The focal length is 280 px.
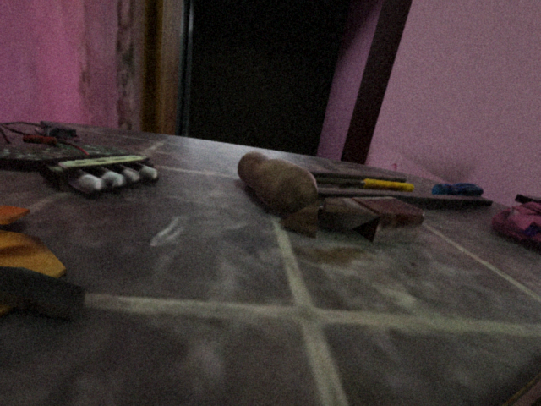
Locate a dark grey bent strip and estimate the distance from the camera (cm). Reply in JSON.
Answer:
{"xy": [20, 293], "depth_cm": 8.4}

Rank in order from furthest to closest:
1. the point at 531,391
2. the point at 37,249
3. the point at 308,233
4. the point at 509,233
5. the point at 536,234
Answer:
1. the point at 509,233
2. the point at 536,234
3. the point at 308,233
4. the point at 37,249
5. the point at 531,391

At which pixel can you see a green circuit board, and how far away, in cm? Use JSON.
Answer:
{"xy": [19, 152], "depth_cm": 21.8}

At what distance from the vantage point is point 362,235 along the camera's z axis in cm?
19.8

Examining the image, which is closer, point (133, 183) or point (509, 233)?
point (133, 183)

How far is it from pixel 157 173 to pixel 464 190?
0.360 metres

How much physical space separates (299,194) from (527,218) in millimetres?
204

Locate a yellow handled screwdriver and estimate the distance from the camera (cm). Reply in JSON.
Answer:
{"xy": [382, 183], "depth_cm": 31.3}

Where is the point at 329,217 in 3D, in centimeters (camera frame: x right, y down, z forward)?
(3.9, 1.0, 18.8)

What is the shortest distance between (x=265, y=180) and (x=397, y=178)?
250 millimetres

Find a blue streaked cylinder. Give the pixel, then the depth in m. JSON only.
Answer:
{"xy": [463, 192], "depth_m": 0.354}

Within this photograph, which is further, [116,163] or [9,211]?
[116,163]

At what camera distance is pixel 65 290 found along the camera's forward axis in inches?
3.58

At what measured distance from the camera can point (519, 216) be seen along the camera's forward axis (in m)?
0.245

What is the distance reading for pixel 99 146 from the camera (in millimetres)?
288

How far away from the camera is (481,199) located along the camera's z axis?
1.166ft

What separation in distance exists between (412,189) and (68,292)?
34.1 centimetres

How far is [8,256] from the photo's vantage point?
109 millimetres

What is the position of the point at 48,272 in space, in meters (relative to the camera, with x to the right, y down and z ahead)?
(-0.082, 0.026, 0.104)

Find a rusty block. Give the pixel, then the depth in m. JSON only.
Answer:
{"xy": [385, 228], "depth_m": 0.189}

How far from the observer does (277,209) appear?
0.669ft

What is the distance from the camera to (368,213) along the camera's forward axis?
0.603 ft

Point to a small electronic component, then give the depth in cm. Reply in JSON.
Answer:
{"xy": [117, 170], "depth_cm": 21.0}
